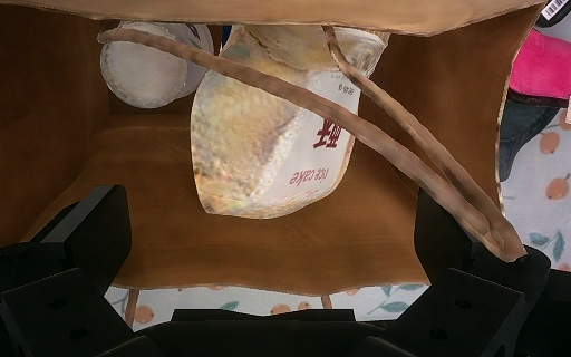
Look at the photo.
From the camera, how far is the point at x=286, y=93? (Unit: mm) Its depth is about 89 millimetres.
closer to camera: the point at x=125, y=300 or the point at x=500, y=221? It looks like the point at x=500, y=221 is nearer.
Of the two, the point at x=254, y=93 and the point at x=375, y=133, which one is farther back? My answer is the point at x=254, y=93.
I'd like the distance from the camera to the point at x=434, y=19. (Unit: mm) Close to 163 millimetres.
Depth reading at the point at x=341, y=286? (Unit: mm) It's roughly 188 millimetres from the lens.
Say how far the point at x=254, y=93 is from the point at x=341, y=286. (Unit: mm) Looks like 83 millimetres.
